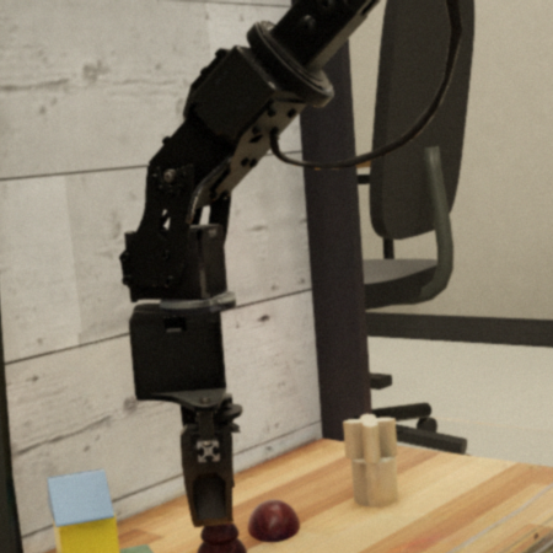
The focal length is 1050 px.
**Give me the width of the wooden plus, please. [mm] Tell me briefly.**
My estimate is 34 millimetres.

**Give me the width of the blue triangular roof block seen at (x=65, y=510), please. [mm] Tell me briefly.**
My estimate is 31 millimetres.

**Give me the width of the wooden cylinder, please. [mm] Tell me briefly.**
My estimate is 28 millimetres.

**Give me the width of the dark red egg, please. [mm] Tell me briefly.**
My estimate is 32 millimetres.

